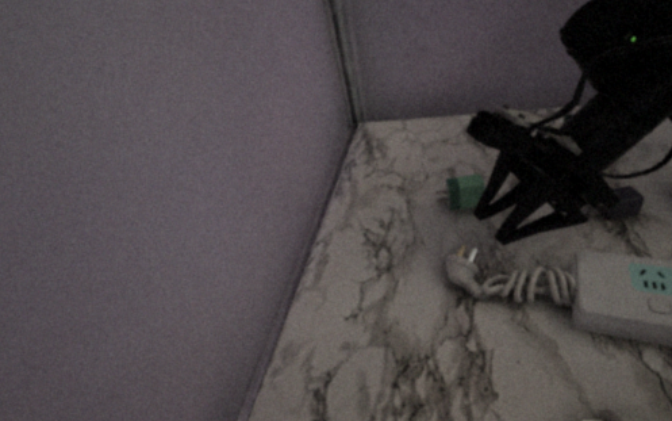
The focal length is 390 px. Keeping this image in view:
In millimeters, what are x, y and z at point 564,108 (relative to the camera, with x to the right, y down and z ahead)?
(175, -78, 294)

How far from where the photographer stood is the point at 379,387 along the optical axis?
0.36 m

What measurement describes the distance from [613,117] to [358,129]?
48.4 centimetres

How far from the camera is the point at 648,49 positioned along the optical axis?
29.5 centimetres

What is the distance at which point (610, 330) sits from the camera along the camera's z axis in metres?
0.35

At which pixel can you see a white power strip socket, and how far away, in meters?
(637, 302), 0.344 meters

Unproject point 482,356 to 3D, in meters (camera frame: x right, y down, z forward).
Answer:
(0.139, 0.139, 0.367)

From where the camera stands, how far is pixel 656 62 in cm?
30.2

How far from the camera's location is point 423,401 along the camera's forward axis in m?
0.35

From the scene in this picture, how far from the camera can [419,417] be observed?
1.108 ft

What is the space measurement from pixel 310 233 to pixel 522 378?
1.070ft

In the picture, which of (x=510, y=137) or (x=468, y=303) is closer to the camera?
(x=510, y=137)

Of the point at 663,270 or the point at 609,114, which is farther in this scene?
the point at 663,270

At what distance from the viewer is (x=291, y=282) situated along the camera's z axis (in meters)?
0.50

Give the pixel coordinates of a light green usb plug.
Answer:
(457, 195)

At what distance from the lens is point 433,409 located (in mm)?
340

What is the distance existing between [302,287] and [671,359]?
36.4 centimetres

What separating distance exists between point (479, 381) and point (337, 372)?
134 millimetres

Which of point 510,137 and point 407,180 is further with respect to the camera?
point 407,180
